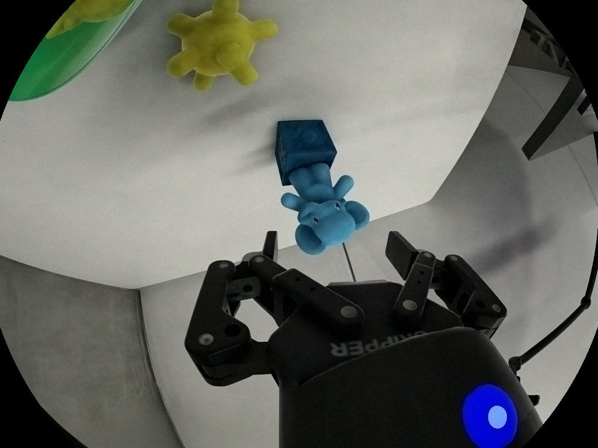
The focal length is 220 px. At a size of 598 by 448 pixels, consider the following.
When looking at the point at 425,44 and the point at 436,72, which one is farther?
the point at 436,72

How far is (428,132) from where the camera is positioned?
0.947 ft

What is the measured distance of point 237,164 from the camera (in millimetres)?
273

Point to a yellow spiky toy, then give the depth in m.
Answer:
(219, 30), 0.082 m

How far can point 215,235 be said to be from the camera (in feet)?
1.510

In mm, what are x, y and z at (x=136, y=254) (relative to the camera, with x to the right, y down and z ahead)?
(-406, 75, 438)

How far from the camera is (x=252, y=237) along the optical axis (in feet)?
1.704

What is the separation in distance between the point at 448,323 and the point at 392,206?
539 mm

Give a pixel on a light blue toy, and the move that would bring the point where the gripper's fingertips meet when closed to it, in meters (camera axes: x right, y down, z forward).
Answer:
(318, 213), offset (-0.009, -0.018, 0.021)

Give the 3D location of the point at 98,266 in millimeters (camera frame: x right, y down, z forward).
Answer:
(-593, 127, 444)

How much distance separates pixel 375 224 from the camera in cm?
62.6

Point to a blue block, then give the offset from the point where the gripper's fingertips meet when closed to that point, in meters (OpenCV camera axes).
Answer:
[313, 133], offset (-0.010, -0.105, 0.049)

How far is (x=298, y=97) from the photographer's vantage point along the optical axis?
7.81 inches

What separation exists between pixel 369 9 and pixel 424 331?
228 millimetres

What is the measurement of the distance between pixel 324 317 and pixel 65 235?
0.531 meters

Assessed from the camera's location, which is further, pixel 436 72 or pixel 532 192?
pixel 532 192

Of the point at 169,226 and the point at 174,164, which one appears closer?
the point at 174,164

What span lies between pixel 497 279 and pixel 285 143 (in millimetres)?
737

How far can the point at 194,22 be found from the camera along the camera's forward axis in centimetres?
7.9

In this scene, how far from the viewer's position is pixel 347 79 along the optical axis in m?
0.186
